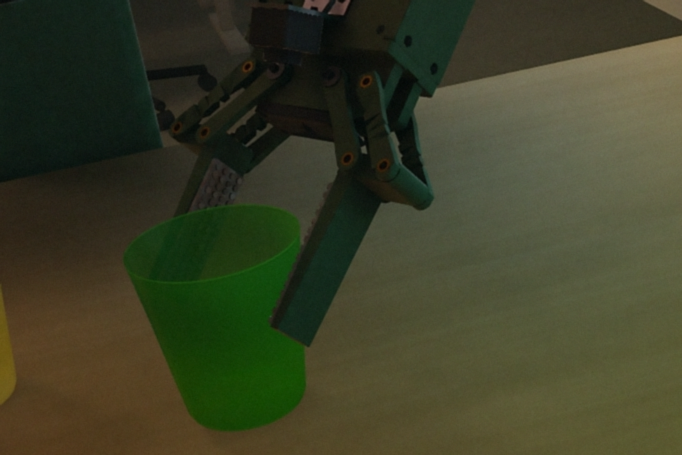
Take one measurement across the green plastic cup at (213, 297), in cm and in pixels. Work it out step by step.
True size ~ 10.4 cm
Edge pixels: (210, 208), (219, 430)
Size in pixels = sqrt((219 - 210)**2 + (430 - 208)**2) = 222 px
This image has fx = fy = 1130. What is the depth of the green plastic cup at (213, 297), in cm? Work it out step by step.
Distance = focal length * true size / size in pixels = 1130 * 10.4 / 222 = 52.9 cm
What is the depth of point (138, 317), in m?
0.63
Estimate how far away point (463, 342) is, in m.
0.56
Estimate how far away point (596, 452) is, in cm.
46.4
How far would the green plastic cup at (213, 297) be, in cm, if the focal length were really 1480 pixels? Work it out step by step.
Distance = focal length * true size / size in pixels = 1480 * 10.4 / 222 = 69.3 cm
